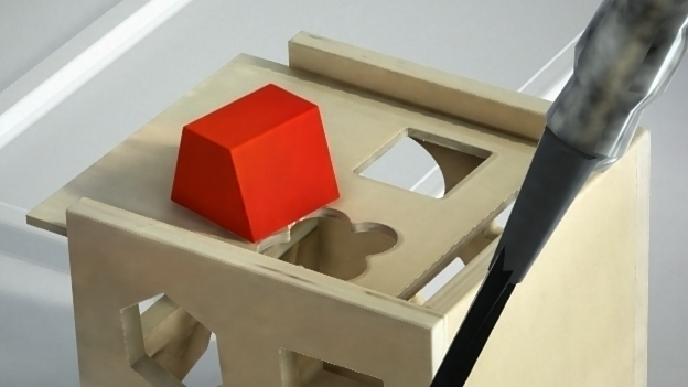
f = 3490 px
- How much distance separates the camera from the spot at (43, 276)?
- 1.36 metres.
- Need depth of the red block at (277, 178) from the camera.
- Around 1.13 metres.
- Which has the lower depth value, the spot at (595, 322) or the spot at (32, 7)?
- I'd say the spot at (595, 322).
